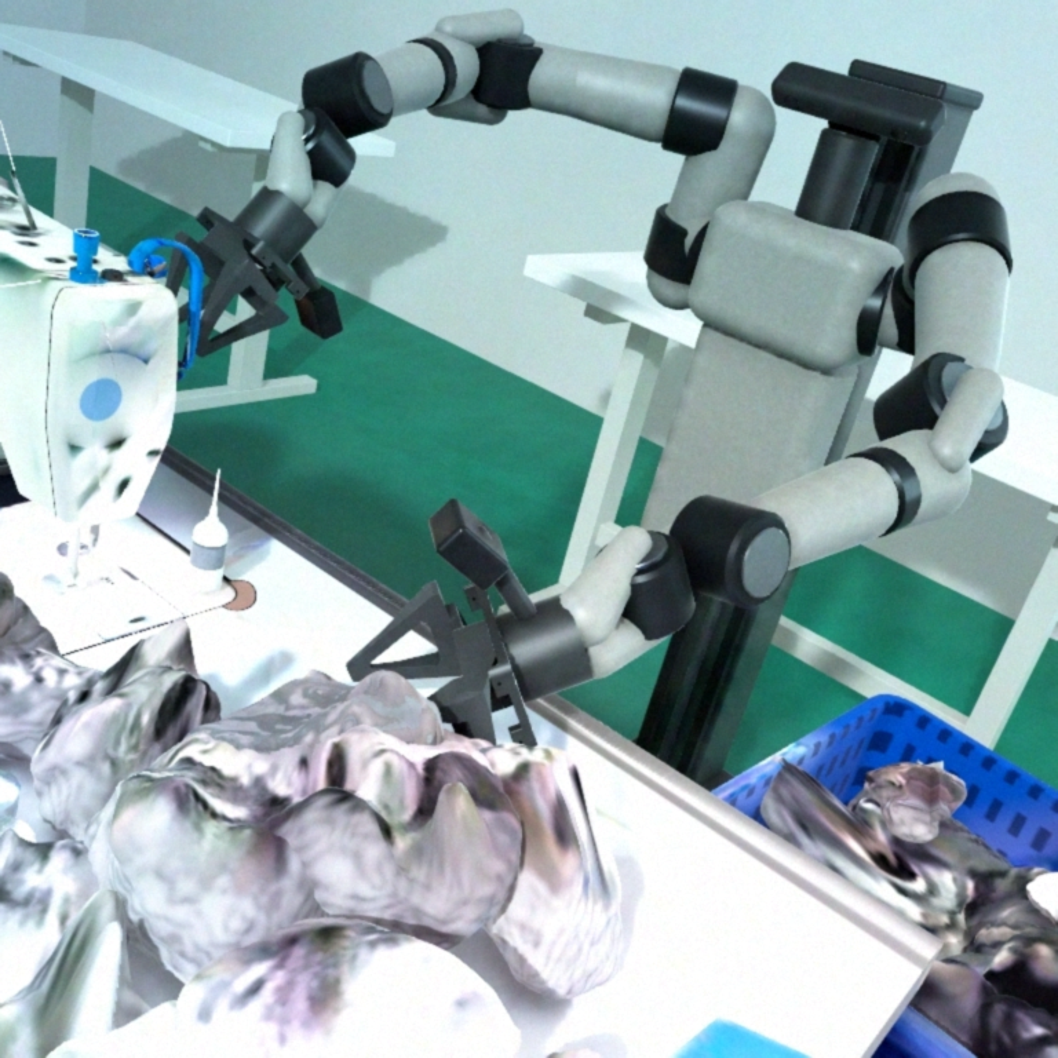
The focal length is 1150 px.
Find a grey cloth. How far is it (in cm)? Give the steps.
Location: (445, 809)
Endpoints: (299, 801), (519, 865)
Size in pixels = √((519 - 299)² + (865 - 801)²) = 229 px
True size ≈ 10.7 cm
Distance from the camera = focal length · true size / size in pixels = 1150 · 10.7 / 229 = 53.7 cm
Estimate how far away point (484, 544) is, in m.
0.647
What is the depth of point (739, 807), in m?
1.024
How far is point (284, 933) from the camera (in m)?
0.496
